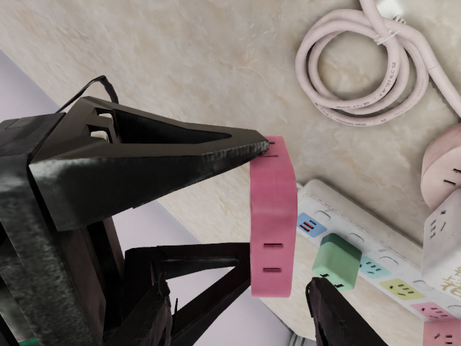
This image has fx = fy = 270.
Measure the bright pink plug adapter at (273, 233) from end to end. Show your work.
True span ≈ 6.9 cm
Edges: (272, 135), (274, 297)
Span in the image = √((274 − 272)² + (297 − 135)²) = 162 px
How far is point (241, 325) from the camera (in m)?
0.683
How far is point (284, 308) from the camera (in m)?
0.632
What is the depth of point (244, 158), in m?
0.104
